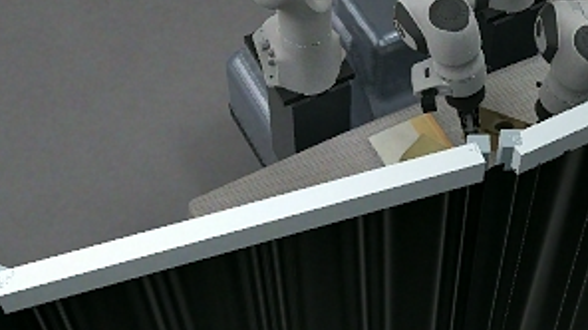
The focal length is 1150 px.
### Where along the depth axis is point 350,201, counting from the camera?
105.7 cm.

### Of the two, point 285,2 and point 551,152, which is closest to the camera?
Point 551,152.

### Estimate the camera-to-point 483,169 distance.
108.1 cm.

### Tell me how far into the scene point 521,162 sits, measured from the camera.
108.3 cm.

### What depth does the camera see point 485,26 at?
260.4 cm.

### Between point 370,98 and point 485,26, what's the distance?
30.6 cm.

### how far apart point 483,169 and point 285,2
115.0 cm.

